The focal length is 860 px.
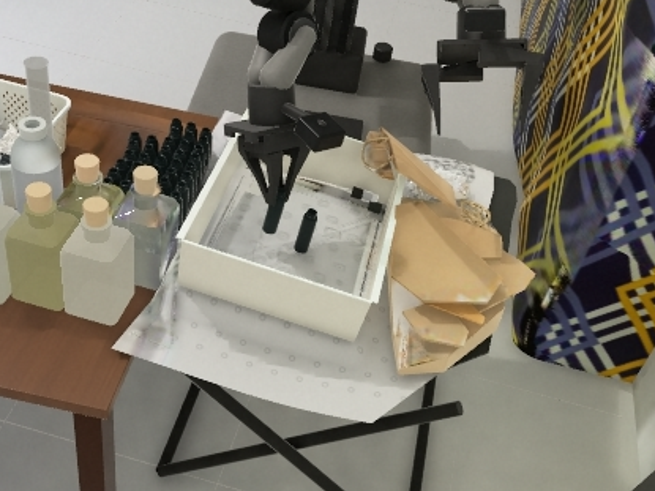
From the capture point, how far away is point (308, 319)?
1.00m

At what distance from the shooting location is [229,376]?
973 mm

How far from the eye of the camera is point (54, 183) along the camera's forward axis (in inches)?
40.08

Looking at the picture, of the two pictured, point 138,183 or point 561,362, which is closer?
point 138,183

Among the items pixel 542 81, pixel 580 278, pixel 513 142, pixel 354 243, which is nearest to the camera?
pixel 354 243

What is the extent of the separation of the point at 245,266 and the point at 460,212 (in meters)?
0.37

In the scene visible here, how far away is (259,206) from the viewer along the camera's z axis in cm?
116.3

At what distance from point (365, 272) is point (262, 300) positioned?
6.79 inches

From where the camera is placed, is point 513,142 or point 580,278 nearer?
point 580,278

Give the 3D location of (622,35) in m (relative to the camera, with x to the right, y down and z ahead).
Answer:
(0.388, -0.276, 1.144)

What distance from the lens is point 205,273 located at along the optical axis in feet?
3.23

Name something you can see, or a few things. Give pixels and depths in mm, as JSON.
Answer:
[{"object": "folding camp stool", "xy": [175, 330], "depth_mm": 996}]

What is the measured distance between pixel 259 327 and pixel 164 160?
0.905ft

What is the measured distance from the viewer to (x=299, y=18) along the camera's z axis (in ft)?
3.21

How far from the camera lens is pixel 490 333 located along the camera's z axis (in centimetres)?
105.0

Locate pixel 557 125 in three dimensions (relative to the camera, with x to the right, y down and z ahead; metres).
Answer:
(0.374, -0.195, 1.413)

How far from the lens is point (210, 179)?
40.86 inches

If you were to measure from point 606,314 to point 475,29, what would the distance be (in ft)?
2.23
